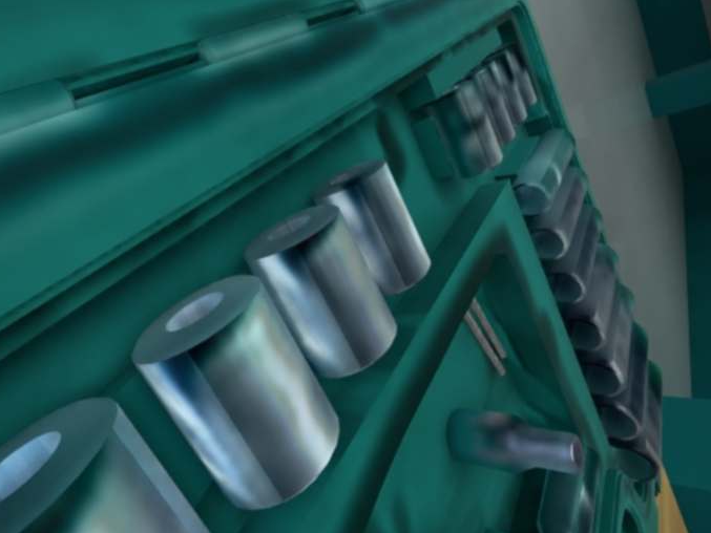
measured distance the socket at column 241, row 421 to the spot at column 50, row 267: 0.023 m.
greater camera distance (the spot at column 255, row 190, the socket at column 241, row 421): The spot at column 255, row 190.
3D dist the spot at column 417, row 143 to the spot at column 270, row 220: 0.054 m.
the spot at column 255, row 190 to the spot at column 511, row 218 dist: 0.082 m.
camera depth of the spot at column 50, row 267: 0.032 m.
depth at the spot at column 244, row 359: 0.043 m.
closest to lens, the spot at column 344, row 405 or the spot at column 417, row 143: The spot at column 344, row 405.
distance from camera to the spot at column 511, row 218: 0.125 m.
